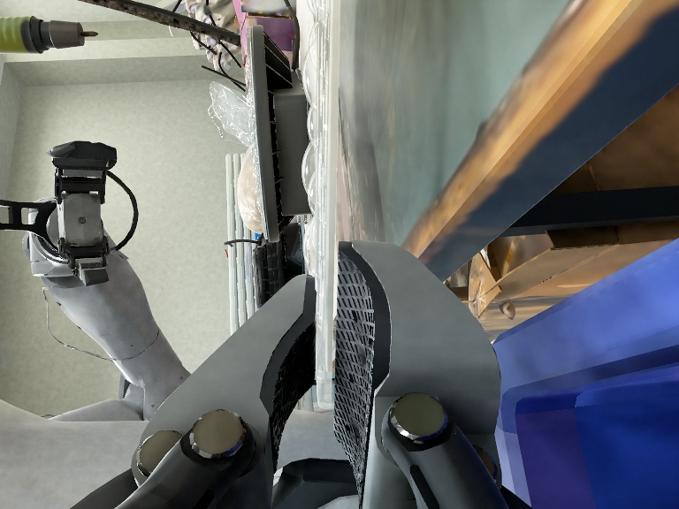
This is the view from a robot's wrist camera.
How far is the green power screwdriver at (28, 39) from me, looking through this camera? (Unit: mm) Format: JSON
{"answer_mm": 540}
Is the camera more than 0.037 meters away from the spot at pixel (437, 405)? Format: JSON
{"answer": true}
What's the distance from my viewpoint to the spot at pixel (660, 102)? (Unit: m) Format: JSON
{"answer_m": 0.712}
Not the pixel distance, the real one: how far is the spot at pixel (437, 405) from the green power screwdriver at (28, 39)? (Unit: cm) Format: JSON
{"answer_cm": 60.8}
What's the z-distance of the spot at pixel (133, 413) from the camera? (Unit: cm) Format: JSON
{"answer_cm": 82.7}
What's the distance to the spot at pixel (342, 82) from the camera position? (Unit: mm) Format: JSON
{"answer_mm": 330}
